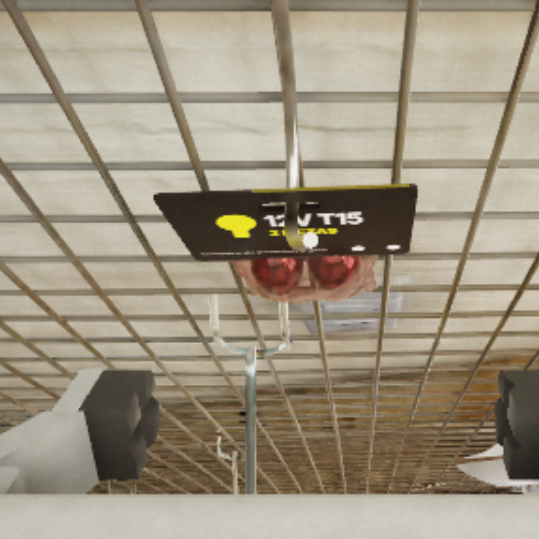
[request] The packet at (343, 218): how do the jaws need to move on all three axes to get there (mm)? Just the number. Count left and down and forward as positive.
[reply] -4, -33, 23
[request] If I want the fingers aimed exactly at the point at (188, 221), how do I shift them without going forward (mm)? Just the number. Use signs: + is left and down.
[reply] 33, -33
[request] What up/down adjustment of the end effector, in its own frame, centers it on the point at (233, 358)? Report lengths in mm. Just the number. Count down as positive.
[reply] 73
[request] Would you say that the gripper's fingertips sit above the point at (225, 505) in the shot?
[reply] yes
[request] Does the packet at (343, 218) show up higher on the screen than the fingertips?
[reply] yes
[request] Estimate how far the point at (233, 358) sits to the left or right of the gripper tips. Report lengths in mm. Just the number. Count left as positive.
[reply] 50
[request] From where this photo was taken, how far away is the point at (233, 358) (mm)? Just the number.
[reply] 294
